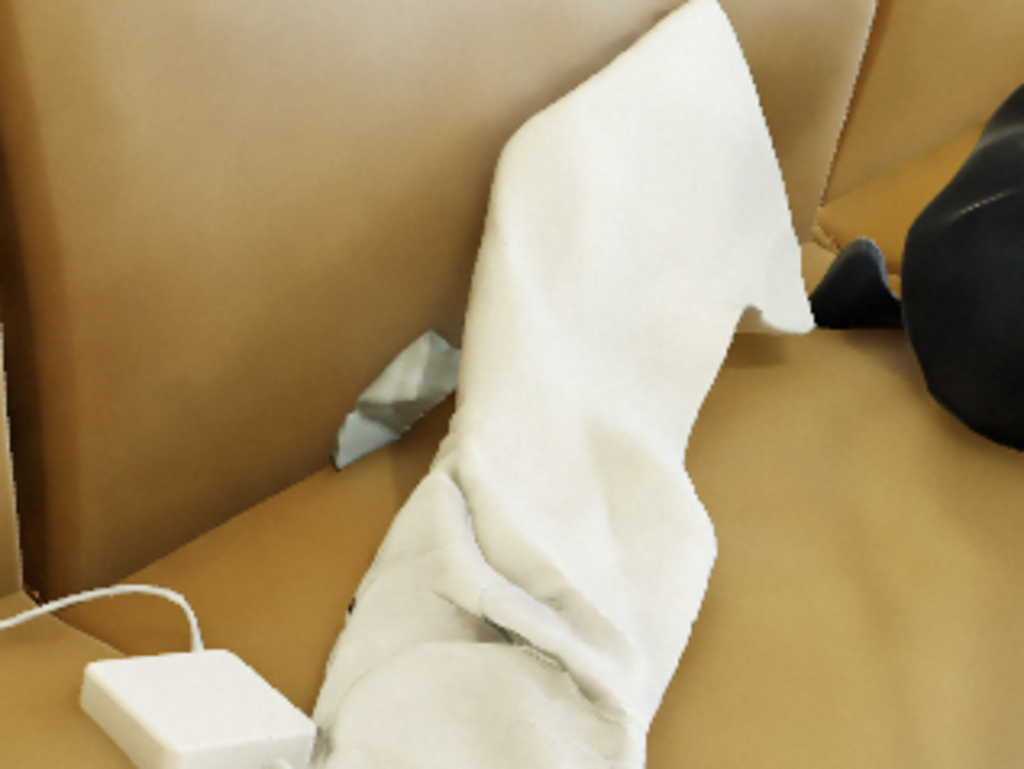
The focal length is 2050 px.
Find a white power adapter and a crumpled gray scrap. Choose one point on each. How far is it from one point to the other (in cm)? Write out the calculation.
White power adapter: at (176, 744), depth ≈ 81.0 cm
Crumpled gray scrap: at (402, 395), depth ≈ 101.1 cm
Offset across the image ≈ 17.7 cm
Depth offset = 101.1 - 81.0 = 20.1 cm
Straight-line distance = sqrt(offset across the image^2 + depth offset^2) = sqrt(17.7^2 + 20.1^2) = 26.8 cm
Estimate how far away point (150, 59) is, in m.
0.836
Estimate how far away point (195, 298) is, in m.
0.900
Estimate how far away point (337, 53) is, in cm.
89.2
